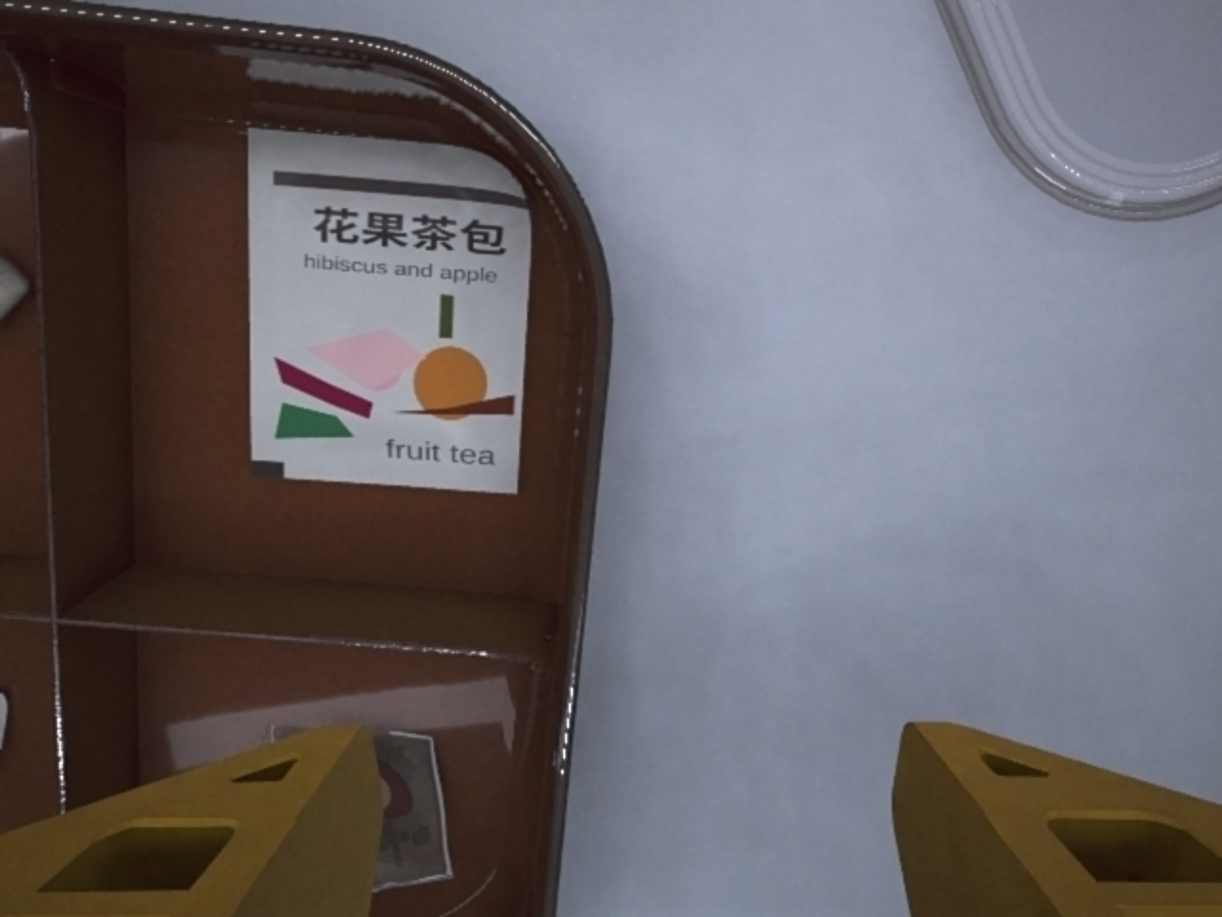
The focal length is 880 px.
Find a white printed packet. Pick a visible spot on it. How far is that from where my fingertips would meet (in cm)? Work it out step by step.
Where the fingertips would meet: at (636, 751), depth ≈ 9.4 cm
White printed packet: at (430, 354), depth ≈ 22.2 cm
Ahead = object depth - fingertip depth = 22.2 - 9.4 = 12.8 cm
Right of the fingertips ≈ -4.8 cm
Down from the fingertips ≈ -5.8 cm
Total distance = √(ahead² + right² + down²) = √(12.8² + (-4.8)² + (-5.8)²) = 14.8 cm
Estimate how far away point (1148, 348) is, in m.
0.239
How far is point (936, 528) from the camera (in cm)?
24.9
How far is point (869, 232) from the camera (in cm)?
23.0
